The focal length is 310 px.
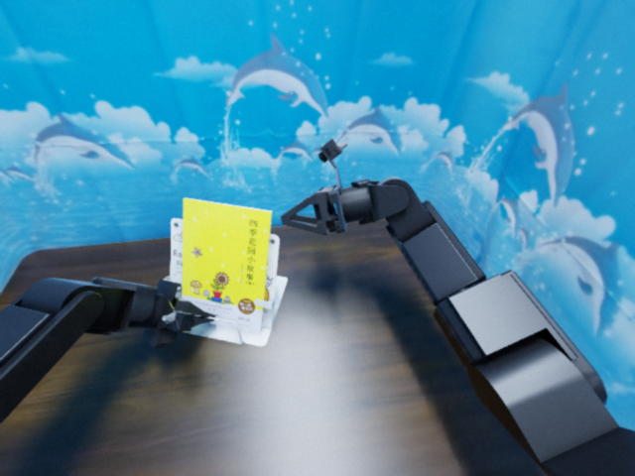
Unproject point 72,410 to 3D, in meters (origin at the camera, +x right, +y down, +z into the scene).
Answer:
(-0.390, 0.274, 0.491)

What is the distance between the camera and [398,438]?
0.476 meters

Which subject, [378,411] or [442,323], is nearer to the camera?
[442,323]

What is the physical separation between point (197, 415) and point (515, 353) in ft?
1.528

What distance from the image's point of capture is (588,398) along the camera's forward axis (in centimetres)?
31.2

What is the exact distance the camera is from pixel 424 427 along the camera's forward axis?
48.7 centimetres

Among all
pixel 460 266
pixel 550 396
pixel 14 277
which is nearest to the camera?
pixel 550 396

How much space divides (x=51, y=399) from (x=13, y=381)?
25.5cm

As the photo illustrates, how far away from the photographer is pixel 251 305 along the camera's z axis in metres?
0.573

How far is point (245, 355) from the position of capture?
560 millimetres

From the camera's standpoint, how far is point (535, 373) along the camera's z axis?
0.331 metres

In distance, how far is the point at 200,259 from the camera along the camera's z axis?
1.852 ft

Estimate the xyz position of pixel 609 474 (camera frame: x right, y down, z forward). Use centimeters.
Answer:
(23.1, 18.7, 24.3)

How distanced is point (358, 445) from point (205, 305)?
353 mm

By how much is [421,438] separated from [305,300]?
30.8 cm

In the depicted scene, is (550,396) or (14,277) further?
(14,277)

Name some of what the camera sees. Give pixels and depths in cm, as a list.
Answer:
- book stand [215,329]: 59.1 cm
- yellow book [213,284]: 57.2 cm

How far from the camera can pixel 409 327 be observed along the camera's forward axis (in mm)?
607
